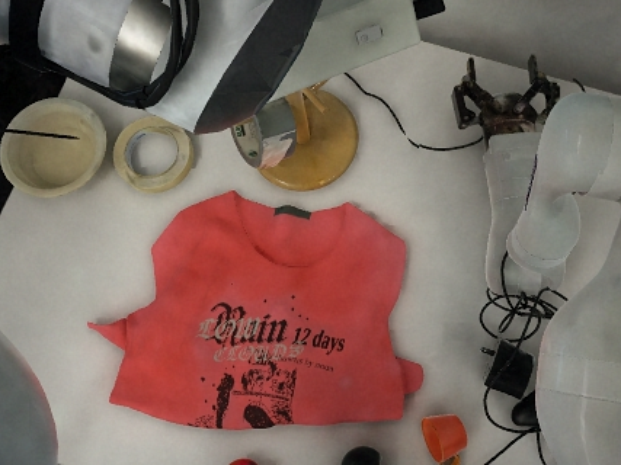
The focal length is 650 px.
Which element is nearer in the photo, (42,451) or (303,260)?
(42,451)

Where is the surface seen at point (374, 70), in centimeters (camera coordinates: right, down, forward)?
(10.0, -25.2, 101.4)

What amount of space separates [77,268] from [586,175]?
2.345 ft

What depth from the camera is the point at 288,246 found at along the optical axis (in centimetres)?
94.1

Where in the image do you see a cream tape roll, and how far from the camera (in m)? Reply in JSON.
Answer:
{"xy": [143, 185], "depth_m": 0.968}

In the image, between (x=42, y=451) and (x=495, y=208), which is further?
(x=495, y=208)

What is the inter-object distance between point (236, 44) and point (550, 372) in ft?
1.304

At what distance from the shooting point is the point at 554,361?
541 mm

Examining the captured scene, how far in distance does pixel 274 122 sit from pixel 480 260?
351 millimetres

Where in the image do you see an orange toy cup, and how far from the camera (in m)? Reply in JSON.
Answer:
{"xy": [451, 438], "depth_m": 0.814}

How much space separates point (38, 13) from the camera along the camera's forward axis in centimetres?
29.3

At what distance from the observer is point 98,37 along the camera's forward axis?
29.5 cm

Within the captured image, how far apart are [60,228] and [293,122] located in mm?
399

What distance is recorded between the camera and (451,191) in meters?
0.953

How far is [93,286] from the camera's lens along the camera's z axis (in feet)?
3.142

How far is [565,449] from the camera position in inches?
20.74

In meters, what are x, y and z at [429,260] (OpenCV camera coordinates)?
(0.170, 0.041, 0.928)

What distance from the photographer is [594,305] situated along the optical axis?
1.757 ft
